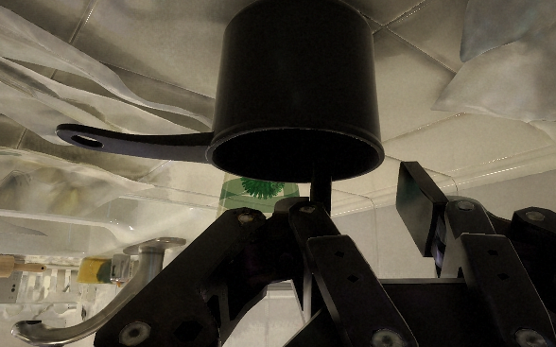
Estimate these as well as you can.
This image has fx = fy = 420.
Which is further off, point [511, 93] or the black measuring cup at [265, 100]?
Answer:
Point [511, 93].
which one is more distant the crumpled wrapper at [51, 175] or point [511, 316]
Answer:
The crumpled wrapper at [51, 175].
How far is point [147, 94] from where the picture was taken (centimeters)?
Answer:
Approx. 25.7 centimetres.
I need the actual distance from the black measuring cup at [265, 100] to the crumpled wrapper at [51, 175], not the on-screen one. (Unit: centimeters)
Answer:
Approx. 32.5 centimetres.
Which is at less depth: point [303, 336] or point [357, 86]?
Answer:
Point [303, 336].
Estimate the camera's range to point [142, 69]. (Unit: centimeters)
Answer:
Approx. 23.0 centimetres.
What's the camera's distance to point [435, 311] (centimeters)?
Answer:
Approx. 8.9 centimetres.
